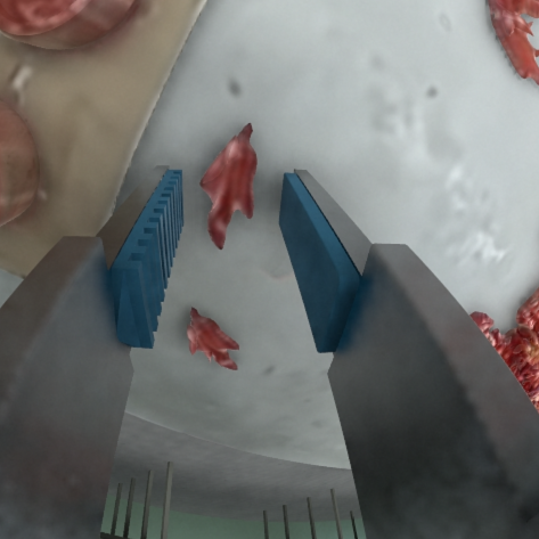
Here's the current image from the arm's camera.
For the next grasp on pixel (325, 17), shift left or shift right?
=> Relative to my fingers, pixel (325, 17) is on my right.
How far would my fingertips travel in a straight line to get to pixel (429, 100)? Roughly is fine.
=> The gap from the gripper tips to pixel (429, 100) is around 7 cm.
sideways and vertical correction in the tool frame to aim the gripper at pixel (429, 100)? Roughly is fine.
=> The sideways and vertical offset from the gripper's axis to pixel (429, 100) is 6 cm right and 3 cm up.
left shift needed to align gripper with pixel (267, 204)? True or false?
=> false
